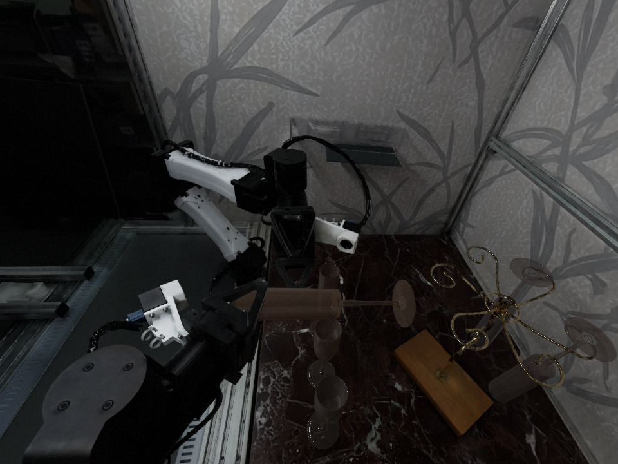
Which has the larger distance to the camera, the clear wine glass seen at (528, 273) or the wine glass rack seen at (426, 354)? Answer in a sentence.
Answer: The wine glass rack is the more distant one.
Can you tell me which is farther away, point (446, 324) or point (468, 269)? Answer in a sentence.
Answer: My answer is point (468, 269).
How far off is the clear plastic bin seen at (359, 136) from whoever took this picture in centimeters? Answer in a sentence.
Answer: That's 85 cm.
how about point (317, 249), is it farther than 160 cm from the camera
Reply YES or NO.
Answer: NO.
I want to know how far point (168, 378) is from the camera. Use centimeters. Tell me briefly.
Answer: 24 cm, roughly.
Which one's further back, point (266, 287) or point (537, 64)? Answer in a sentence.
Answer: My answer is point (537, 64).
